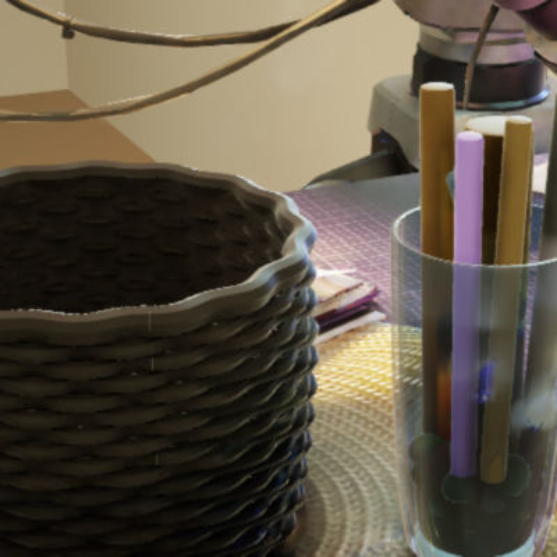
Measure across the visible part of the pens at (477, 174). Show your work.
True size ≈ 3.9 cm
Endpoints: (420, 174), (533, 174)
Size in the image = 533 − 420 = 113 px
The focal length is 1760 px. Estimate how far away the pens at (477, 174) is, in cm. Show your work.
Depth = focal length × true size ÷ size in the image = 1760 × 3.9 ÷ 113 = 60.7 cm
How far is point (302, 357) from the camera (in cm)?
61.4
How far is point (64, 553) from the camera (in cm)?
57.8
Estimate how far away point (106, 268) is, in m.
0.70
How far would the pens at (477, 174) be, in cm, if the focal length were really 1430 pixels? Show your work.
Depth = focal length × true size ÷ size in the image = 1430 × 3.9 ÷ 113 = 49.4 cm
